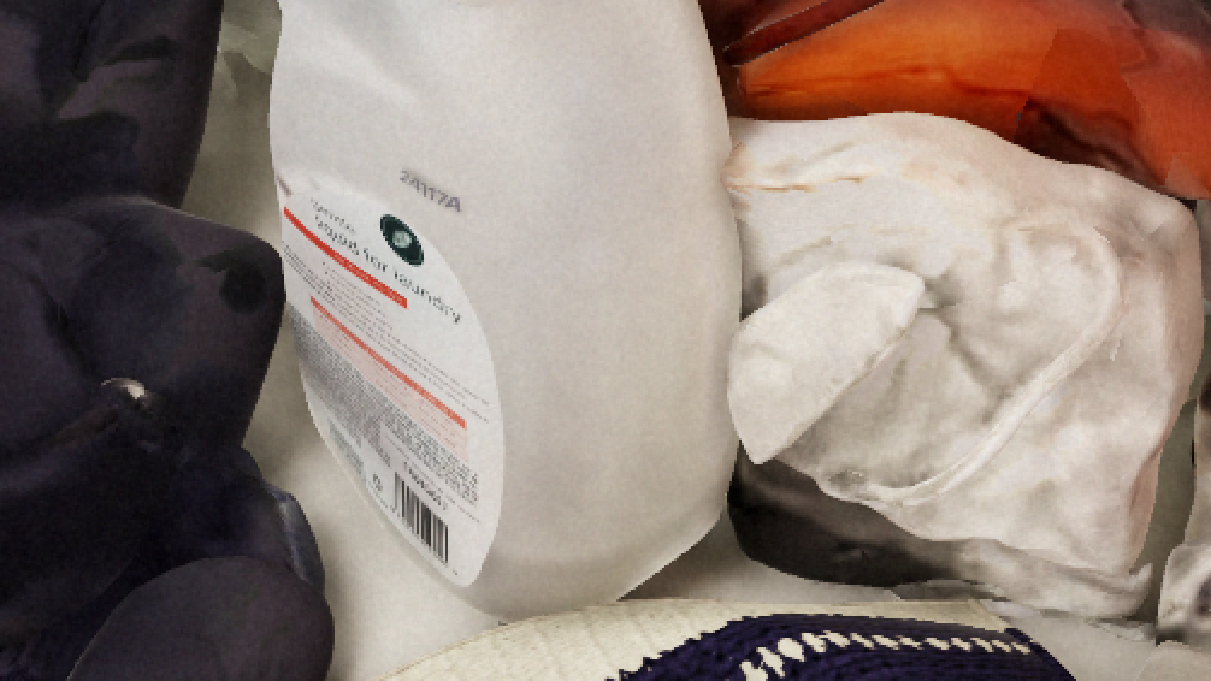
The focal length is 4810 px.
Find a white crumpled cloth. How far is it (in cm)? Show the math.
Position in the image: (961, 309)
Edges: (741, 287), (1191, 381)
Apparent size = sqrt((1191 - 741)^2 + (381 - 287)^2) = 460 px
True size: about 13.9 cm
Distance = focal length * true size / apparent size = 4810 * 13.9 / 460 = 145.3 cm
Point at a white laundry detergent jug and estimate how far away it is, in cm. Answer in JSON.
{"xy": [579, 70], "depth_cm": 137.6}
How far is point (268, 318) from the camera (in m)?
1.514
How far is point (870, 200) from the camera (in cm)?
142.0
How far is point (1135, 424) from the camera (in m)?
1.461
